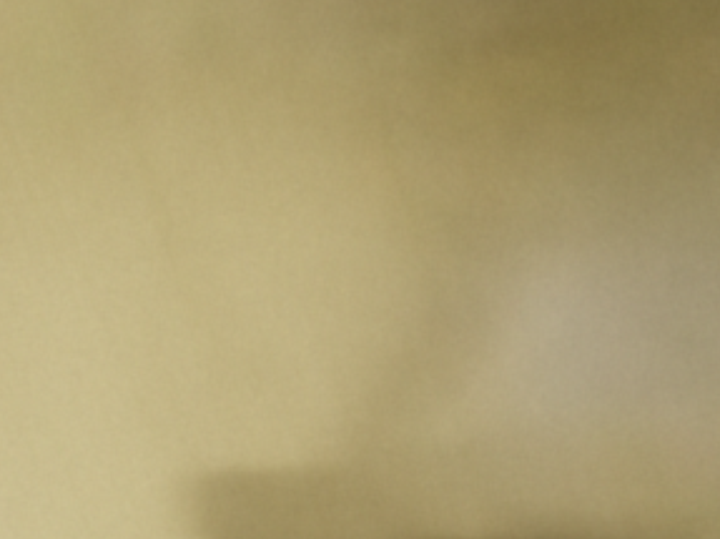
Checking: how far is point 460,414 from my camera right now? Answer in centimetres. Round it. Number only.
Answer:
12
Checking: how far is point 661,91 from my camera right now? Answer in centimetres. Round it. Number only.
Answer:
9
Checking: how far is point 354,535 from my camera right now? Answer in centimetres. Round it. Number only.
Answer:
14
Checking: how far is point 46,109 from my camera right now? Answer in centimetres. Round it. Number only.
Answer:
15
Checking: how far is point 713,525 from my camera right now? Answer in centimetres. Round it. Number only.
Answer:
10
